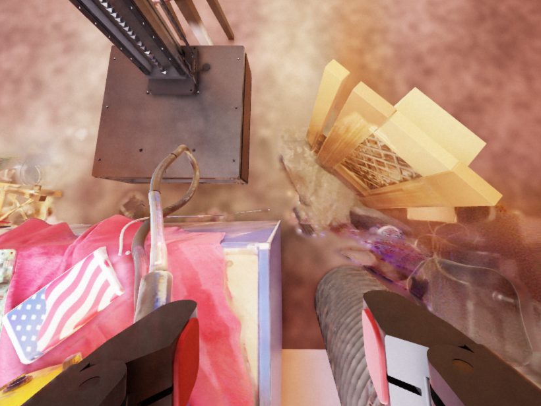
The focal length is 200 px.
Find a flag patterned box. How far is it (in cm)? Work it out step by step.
Location: (86, 279)
Edge pixels: (48, 283), (80, 328)
Span in pixels = sqrt((80 - 48)**2 + (328 - 283)**2) = 55 px
Actual span ~ 7.2 cm
Depth = focal length * actual span / span in pixels = 200 * 7.2 / 55 = 26.2 cm
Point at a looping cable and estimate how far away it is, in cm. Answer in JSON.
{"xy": [158, 234], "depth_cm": 26.0}
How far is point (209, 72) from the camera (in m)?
0.765
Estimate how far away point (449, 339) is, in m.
0.088
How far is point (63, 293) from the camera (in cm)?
26.7
